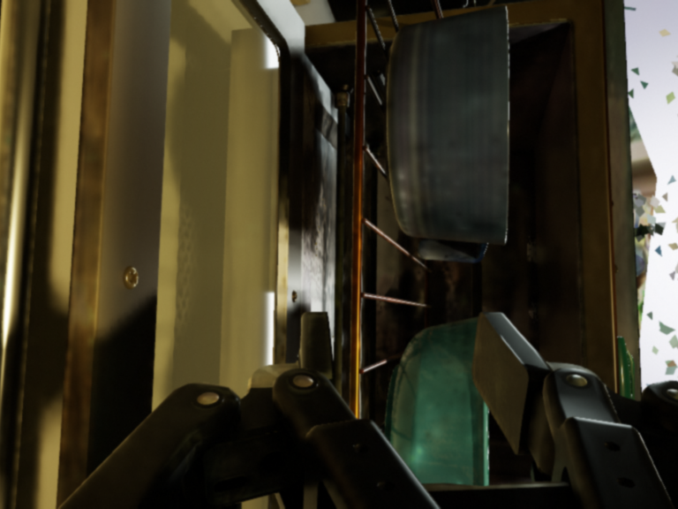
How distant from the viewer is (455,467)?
21.9cm

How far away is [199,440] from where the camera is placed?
103 mm

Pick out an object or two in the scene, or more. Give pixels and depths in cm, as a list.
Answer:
- blue-grey container (470, 178): 24.0 cm

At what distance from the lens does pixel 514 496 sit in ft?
0.308

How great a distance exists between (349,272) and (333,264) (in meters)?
0.057

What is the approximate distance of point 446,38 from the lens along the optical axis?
245mm

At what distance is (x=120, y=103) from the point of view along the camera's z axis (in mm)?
189

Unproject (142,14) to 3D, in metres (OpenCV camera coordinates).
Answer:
(-0.066, -0.081, 0.201)

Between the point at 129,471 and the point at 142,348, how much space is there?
11.4 centimetres

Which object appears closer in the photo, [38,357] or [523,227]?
[38,357]

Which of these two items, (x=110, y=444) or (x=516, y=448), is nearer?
(x=516, y=448)

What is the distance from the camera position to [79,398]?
17.6 centimetres

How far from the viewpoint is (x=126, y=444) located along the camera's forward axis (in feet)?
0.320

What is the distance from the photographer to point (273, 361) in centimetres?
33.4

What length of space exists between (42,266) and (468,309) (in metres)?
0.449

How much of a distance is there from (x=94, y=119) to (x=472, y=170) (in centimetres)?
14.0

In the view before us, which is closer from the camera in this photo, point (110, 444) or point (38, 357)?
point (110, 444)

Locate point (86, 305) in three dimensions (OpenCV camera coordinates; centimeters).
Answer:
(-7.6, 1.5, 17.8)
